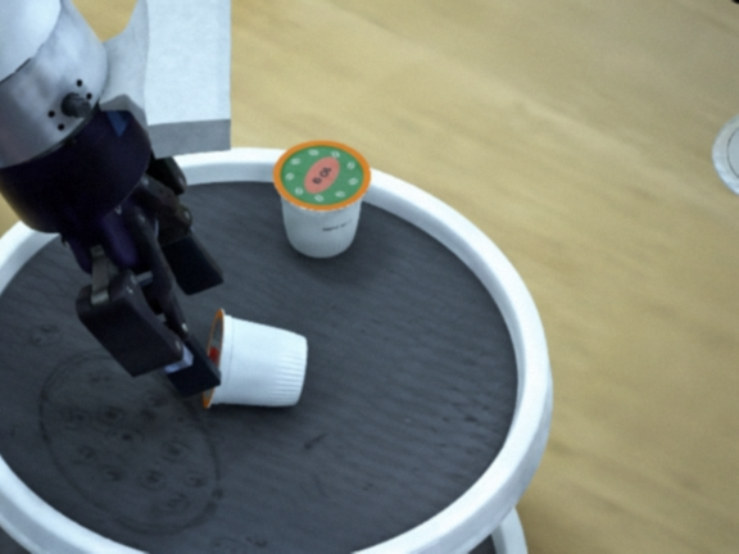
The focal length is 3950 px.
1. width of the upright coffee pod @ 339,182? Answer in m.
0.04
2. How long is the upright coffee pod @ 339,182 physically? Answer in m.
0.06
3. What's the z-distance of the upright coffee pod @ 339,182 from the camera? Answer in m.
2.02
